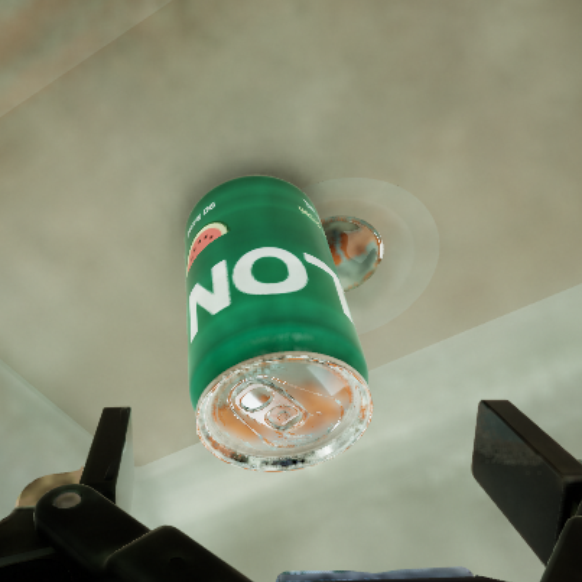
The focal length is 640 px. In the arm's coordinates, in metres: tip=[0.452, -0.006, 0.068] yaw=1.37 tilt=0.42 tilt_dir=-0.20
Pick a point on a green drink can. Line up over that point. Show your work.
Green drink can: pixel (305, 370)
Spot straight below the gripper: (288, 372)
Offset right in the picture ≈ 0.005 m
Offset up in the picture ≈ 0.001 m
Picture right, in the arm's axes = (cos(yaw), sin(yaw)) = (cos(1.37), sin(1.37)) = (0.199, 0.980)
Picture up, in the arm's axes = (-sin(yaw), cos(yaw)) = (-0.980, 0.199)
Move = offset right × picture right + offset up × picture up = 0.005 × (0.199, 0.980) + 0.001 × (-0.980, 0.199) = (0.000, 0.005) m
Target = tip + move = (0.452, -0.006) + (0.000, 0.005) = (0.452, -0.001) m
Distance to move = √(0.000² + 0.005²) = 0.005 m
Lined up to begin with (within 0.02 m)? 0.005 < 0.02, so yes
